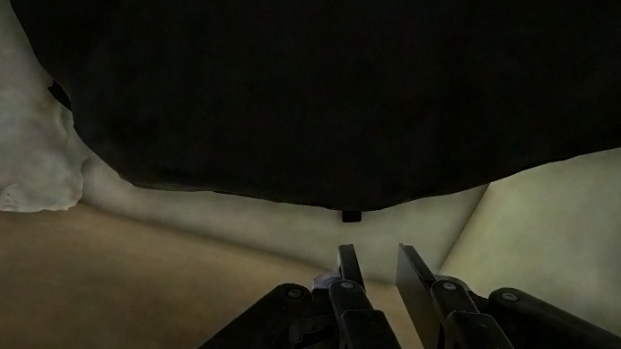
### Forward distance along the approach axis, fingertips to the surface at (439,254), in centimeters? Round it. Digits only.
6

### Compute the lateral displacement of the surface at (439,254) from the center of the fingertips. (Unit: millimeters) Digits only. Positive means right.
54

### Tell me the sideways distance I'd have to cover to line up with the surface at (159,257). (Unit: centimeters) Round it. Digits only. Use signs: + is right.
-11

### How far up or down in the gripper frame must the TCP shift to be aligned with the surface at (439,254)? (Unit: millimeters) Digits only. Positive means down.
24

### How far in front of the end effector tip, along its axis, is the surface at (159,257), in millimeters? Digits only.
17

